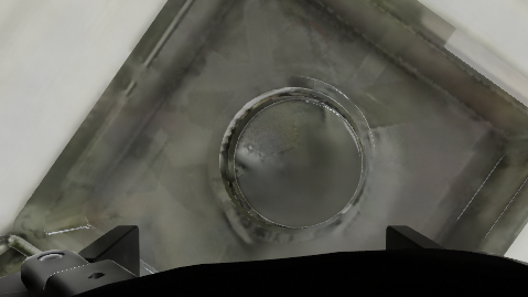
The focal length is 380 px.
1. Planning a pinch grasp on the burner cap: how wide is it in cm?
Maybe 6 cm.
